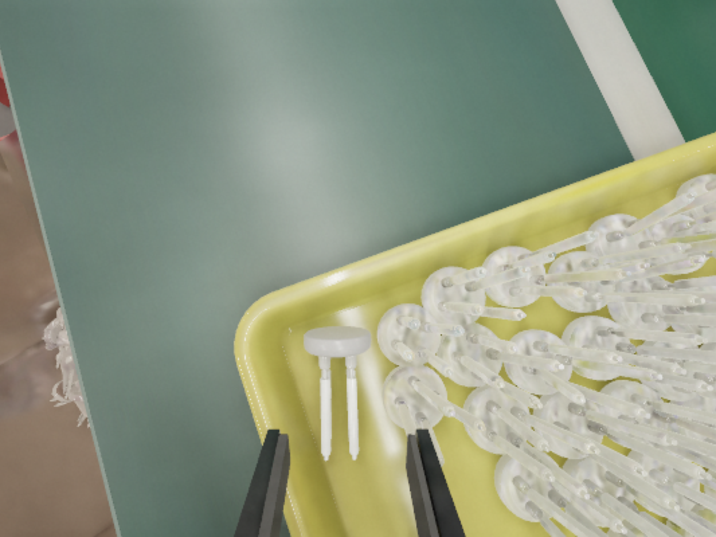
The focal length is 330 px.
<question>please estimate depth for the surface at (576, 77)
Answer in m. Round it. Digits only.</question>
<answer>0.25</answer>
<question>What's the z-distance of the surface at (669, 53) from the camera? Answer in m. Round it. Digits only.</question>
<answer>0.37</answer>
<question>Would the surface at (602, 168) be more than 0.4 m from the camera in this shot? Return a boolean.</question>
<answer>False</answer>
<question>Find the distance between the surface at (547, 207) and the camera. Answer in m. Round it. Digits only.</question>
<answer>0.18</answer>
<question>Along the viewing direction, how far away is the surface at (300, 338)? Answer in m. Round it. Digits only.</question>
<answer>0.20</answer>
